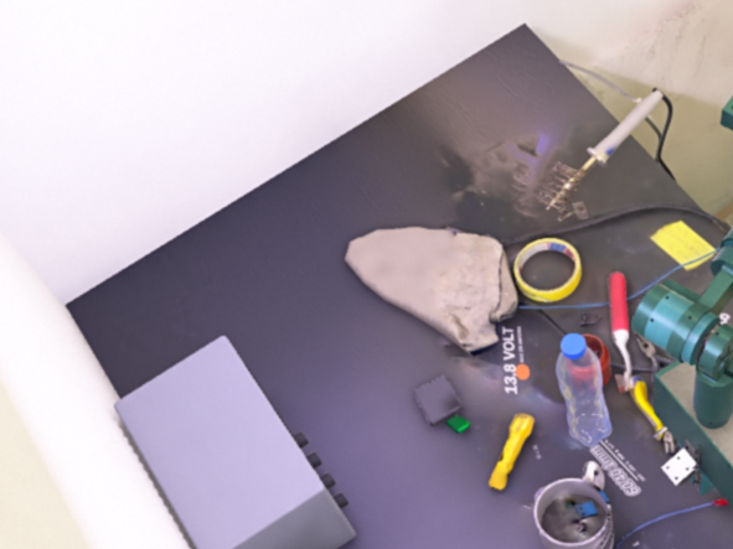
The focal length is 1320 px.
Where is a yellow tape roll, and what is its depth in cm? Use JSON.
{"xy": [527, 252], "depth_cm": 177.5}
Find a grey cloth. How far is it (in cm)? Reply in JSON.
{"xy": [432, 278], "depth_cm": 177.5}
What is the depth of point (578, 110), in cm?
188.5
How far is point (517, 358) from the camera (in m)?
1.722
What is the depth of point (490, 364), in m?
1.724
